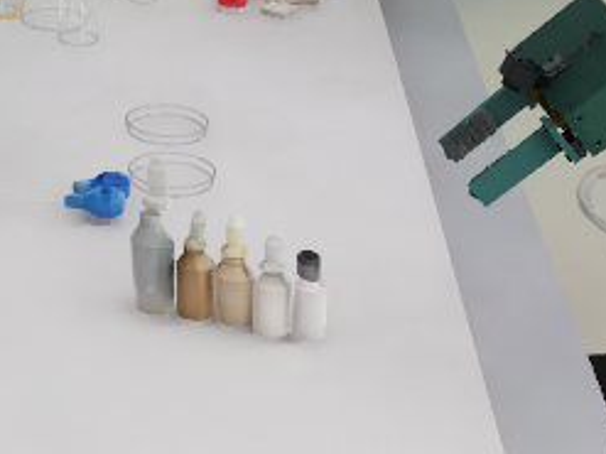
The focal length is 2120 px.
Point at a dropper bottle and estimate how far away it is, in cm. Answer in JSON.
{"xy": [145, 239], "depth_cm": 177.1}
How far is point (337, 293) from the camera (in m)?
1.871
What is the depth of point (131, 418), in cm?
163.4
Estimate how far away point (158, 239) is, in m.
1.771
